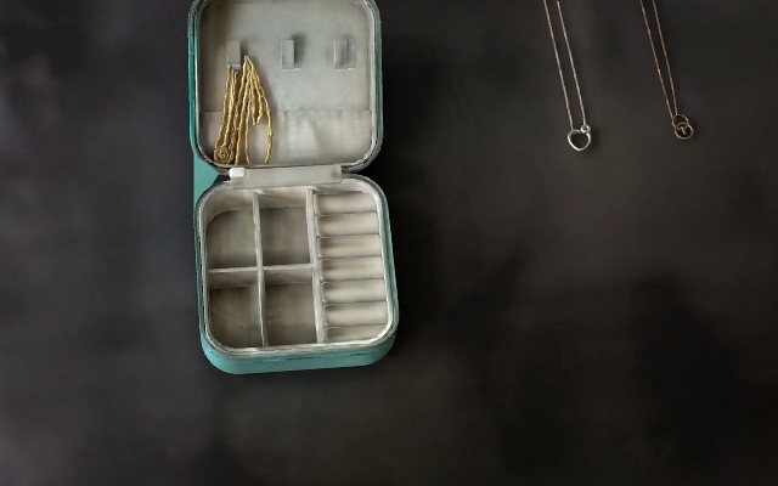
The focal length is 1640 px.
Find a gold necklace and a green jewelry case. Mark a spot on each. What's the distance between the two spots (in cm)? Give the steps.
Gold necklace: pixel (226, 153), depth ≈ 82.9 cm
Green jewelry case: pixel (320, 270), depth ≈ 80.7 cm
Difference in the image plane ≈ 7.6 cm
Depth difference = 82.9 - 80.7 = 2.2 cm
Straight-line distance = √(difference in the image plane² + depth difference²) = √(7.6² + 2.2²) = 7.9 cm
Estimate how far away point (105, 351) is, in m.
0.811
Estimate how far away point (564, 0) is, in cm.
91.0
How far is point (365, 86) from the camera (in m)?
0.845
